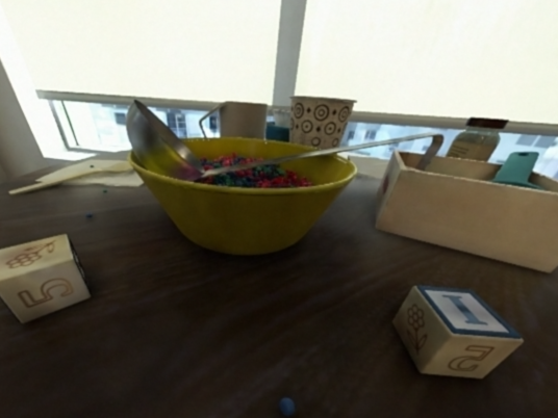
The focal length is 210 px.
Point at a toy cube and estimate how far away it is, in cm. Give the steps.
Pixel: (46, 269)
Edges: (23, 244), (50, 312)
Span in pixels = sqrt((50 - 23)^2 + (312 - 244)^2) = 73 px
Actual span: about 3.9 cm
Depth = focal length * actual span / span in pixels = 210 * 3.9 / 73 = 11.2 cm
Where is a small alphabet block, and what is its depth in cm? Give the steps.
Pixel: (435, 323)
Edges: (416, 365), (481, 300)
Span in pixels = sqrt((481 - 416)^2 + (365 - 300)^2) = 92 px
Actual span: about 4.4 cm
Depth = focal length * actual span / span in pixels = 210 * 4.4 / 92 = 10.0 cm
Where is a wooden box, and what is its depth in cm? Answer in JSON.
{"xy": [455, 216], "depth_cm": 18.5}
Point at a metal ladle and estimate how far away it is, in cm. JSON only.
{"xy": [163, 161], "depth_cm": 14.1}
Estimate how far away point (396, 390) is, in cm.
9.4
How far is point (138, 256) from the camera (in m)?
0.161
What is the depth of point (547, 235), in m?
0.165
